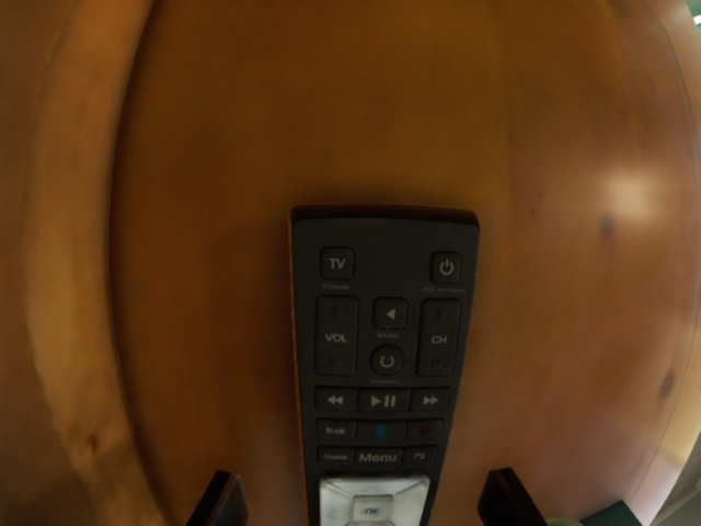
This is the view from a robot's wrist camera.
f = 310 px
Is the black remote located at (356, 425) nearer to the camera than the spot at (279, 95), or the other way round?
The black remote located at (356, 425).
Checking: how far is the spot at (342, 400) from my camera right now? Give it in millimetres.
Approximately 76 millimetres.
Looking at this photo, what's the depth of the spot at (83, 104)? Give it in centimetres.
Approximately 7.3 centimetres.
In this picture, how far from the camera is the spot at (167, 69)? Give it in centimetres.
Approximately 9.6 centimetres.
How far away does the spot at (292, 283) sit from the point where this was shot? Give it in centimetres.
Approximately 7.6 centimetres.
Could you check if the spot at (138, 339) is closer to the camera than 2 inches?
No.
